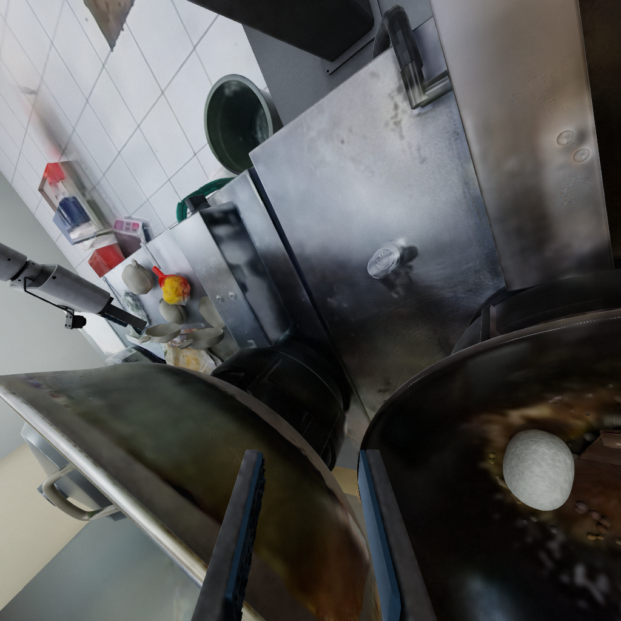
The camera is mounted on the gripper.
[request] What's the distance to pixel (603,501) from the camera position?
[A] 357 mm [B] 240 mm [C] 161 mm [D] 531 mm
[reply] [B]
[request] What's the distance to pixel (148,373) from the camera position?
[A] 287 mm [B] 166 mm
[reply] [A]
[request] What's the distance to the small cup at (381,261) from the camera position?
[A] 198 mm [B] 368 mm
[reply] [B]
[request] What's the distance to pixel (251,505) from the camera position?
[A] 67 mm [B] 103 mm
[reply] [B]
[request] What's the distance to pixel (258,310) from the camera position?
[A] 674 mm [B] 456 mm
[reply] [B]
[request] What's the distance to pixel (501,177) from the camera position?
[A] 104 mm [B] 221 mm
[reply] [B]
